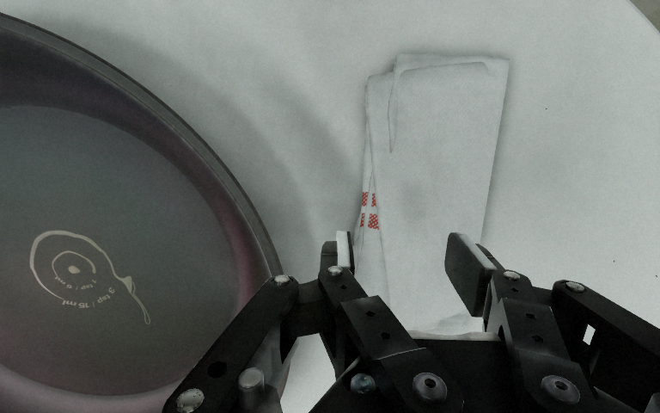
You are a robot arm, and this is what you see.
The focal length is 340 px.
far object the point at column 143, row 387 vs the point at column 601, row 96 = the point at column 143, row 387
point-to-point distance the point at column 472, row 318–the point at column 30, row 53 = 11.9 in
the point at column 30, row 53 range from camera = 6.3 in
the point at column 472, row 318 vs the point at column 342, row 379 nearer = the point at column 342, row 379
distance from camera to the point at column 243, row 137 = 8.1 in
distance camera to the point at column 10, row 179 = 8.4 in
